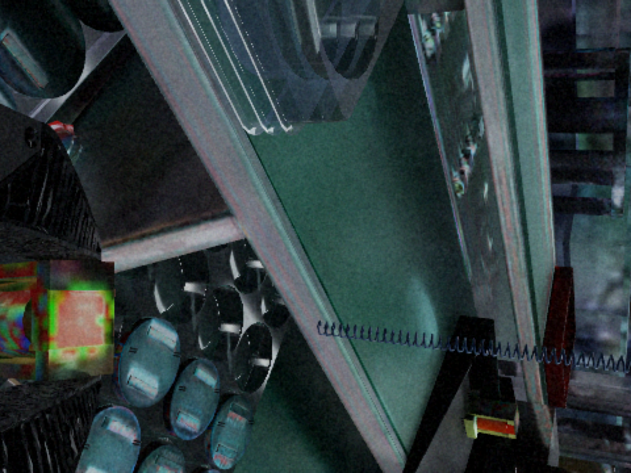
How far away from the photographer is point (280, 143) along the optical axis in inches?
11.94

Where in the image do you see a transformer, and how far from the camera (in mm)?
(78, 309), 183 mm

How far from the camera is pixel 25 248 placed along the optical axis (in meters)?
0.165

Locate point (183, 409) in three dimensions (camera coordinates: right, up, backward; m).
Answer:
(-0.098, -0.128, -0.493)

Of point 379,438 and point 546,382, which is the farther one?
point 546,382

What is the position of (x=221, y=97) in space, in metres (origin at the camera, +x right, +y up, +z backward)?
(-0.037, 0.054, -0.259)

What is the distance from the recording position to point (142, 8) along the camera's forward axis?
9.20 inches

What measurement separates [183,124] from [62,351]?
4.88 inches

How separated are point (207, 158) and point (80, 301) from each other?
4.61 inches

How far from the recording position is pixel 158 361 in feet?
1.522

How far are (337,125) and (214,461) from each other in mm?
314

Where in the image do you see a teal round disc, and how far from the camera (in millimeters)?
(193, 410), 504 millimeters

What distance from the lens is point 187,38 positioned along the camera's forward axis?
239 mm

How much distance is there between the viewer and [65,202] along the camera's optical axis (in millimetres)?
162

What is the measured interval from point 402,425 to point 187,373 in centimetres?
16.6

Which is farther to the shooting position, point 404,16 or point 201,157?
point 404,16

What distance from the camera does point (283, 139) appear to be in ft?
1.001

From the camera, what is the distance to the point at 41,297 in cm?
17.9

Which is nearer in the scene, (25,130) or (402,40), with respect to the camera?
(25,130)
